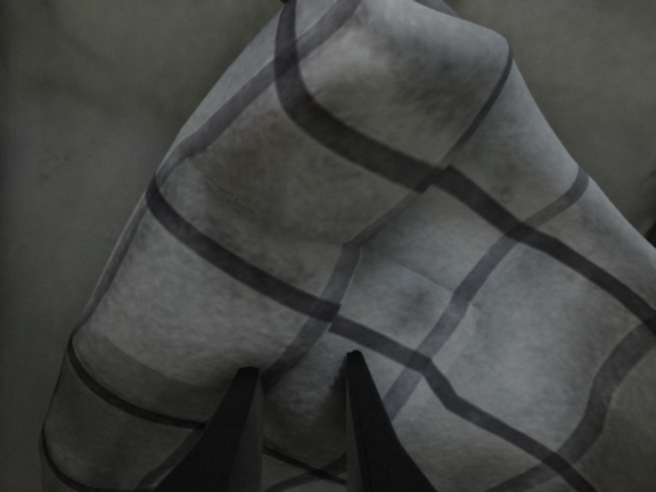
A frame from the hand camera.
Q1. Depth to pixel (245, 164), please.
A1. Estimated at 94 millimeters.

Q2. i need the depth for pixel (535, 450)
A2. Pixel (535, 450) sits about 131 millimeters away.

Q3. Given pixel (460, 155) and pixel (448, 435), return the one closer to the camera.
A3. Pixel (460, 155) is nearer.

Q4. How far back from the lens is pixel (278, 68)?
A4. About 88 millimeters from the camera.

